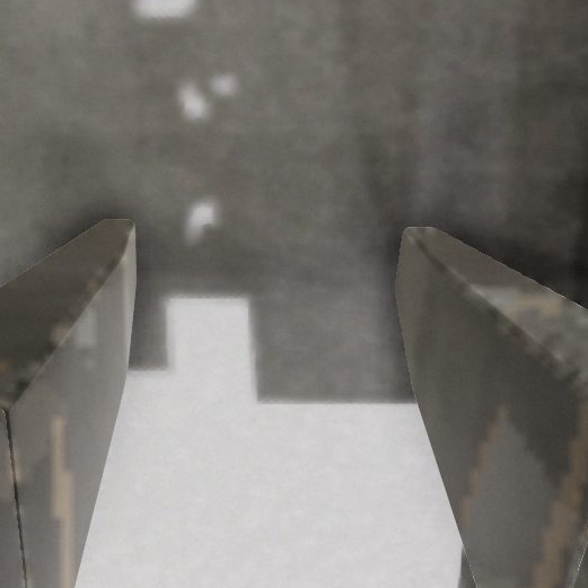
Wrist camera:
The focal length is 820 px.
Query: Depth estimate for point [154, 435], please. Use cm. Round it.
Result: About 12 centimeters.
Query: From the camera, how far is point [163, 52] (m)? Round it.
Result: About 0.11 meters.
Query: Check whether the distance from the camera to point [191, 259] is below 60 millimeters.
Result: No.
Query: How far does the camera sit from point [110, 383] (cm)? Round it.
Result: About 9 centimeters.
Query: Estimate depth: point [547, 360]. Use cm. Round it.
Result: About 7 centimeters.
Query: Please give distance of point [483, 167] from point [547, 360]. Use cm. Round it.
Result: About 5 centimeters.
